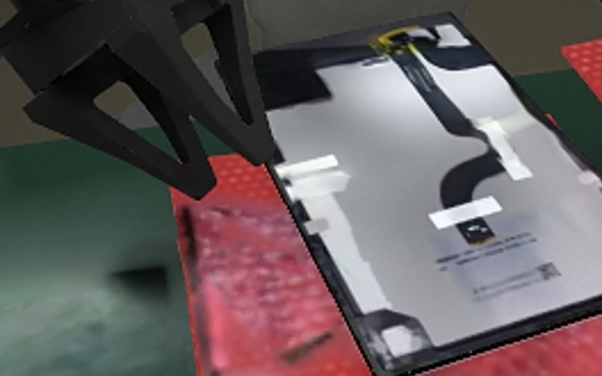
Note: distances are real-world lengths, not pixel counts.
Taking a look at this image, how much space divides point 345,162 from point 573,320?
13.9 centimetres

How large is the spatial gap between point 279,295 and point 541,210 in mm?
131

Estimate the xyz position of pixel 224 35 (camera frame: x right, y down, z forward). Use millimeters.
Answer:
(-31, -61, 388)

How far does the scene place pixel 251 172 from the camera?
0.492m

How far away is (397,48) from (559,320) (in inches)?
8.41

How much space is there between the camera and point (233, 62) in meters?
0.387

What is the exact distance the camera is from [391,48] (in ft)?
1.849

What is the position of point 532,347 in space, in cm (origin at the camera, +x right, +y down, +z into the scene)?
(9.7, 6.7, 40.7)

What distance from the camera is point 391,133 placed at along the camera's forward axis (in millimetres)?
504

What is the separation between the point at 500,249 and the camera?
0.440m

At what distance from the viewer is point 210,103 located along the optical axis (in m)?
0.368

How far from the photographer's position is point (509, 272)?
0.429m

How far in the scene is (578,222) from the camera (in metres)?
0.452

